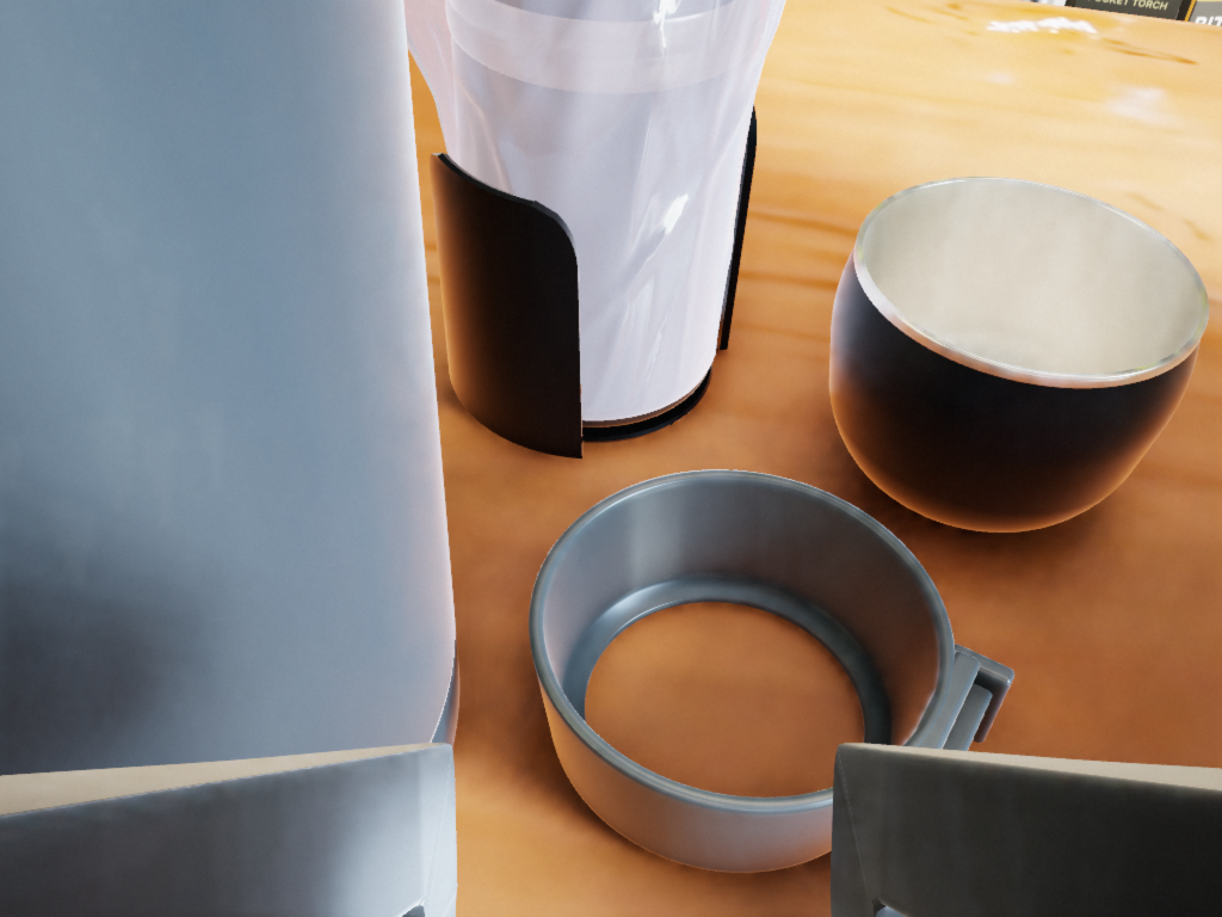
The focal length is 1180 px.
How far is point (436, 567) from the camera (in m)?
0.185
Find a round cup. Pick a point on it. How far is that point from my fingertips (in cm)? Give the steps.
Where the fingertips would meet: at (643, 825), depth ≈ 9.4 cm
Round cup: at (995, 308), depth ≈ 29.5 cm
Ahead = object depth - fingertip depth = 29.5 - 9.4 = 20.1 cm
Right of the fingertips ≈ 9.3 cm
Down from the fingertips ≈ -6.6 cm
Straight-line distance = √(ahead² + right² + down²) = √(20.1² + 9.3² + (-6.6)²) = 23.1 cm
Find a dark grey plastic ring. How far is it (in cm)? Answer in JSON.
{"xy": [824, 543], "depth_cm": 24.0}
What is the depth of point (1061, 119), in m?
0.416
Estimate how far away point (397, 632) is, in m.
0.171
